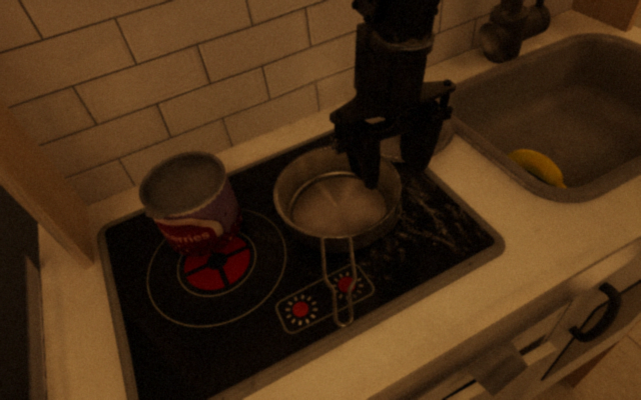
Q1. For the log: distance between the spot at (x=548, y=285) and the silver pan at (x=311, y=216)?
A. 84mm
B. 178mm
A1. B

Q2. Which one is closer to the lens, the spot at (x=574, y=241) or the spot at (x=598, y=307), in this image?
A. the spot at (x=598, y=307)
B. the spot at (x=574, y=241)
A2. B

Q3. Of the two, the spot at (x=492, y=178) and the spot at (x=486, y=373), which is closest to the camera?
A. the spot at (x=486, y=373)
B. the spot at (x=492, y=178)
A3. A

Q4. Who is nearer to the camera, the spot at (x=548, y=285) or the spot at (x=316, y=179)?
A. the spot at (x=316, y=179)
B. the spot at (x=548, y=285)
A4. B

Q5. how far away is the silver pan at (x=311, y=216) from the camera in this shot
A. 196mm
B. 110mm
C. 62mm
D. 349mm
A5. D

